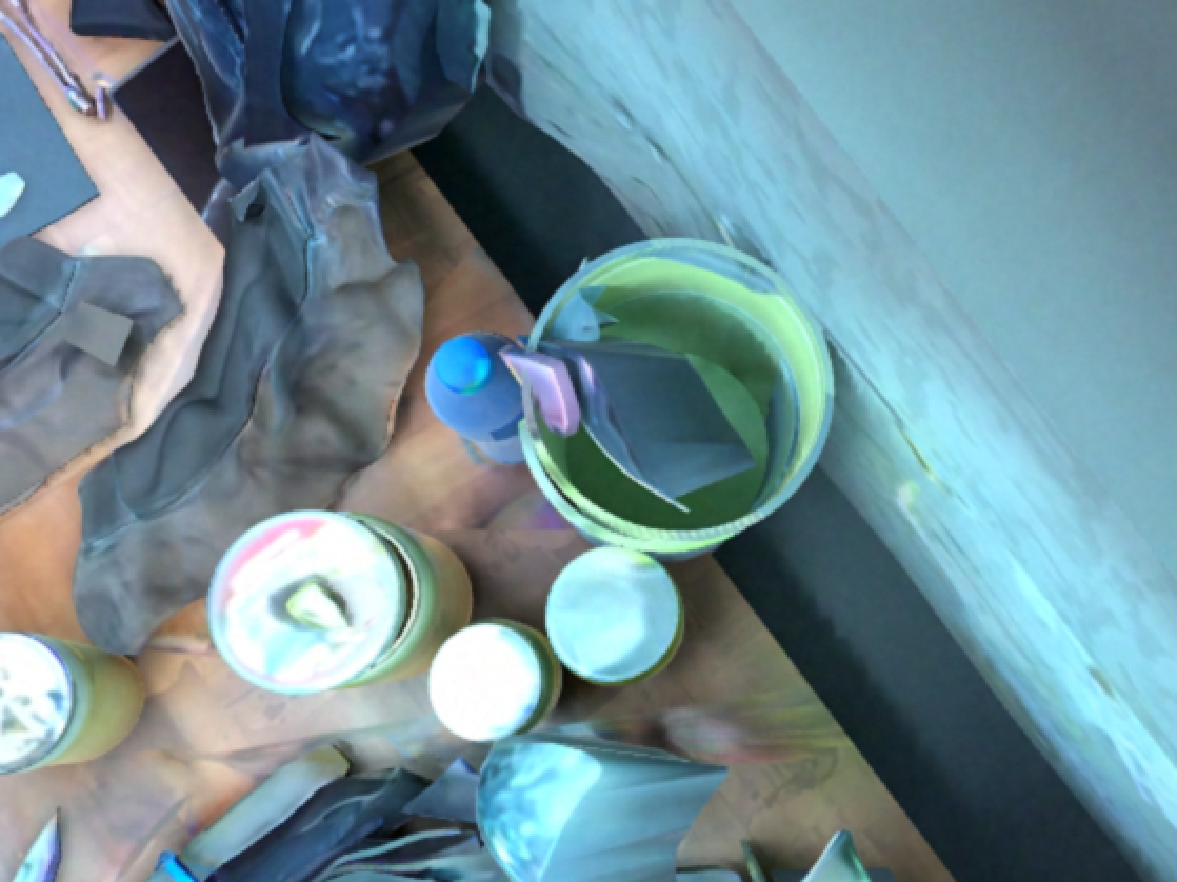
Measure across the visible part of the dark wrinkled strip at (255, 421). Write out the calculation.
Physical span: about 33.7 cm
Edge pixels: (134, 654), (376, 191)
Span in the image = sqrt((376 - 134)^2 + (654 - 191)^2) = 522 px
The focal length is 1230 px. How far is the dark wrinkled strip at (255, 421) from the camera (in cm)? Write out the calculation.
Distance = focal length * physical span / span in the image = 1230 * 33.7 / 522 = 79.4 cm
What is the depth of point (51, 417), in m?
0.83
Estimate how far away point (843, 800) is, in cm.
83.2
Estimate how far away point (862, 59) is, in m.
0.45
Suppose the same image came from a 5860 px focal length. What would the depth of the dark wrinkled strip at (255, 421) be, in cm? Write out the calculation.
Distance = focal length * physical span / span in the image = 5860 * 33.7 / 522 = 378.3 cm
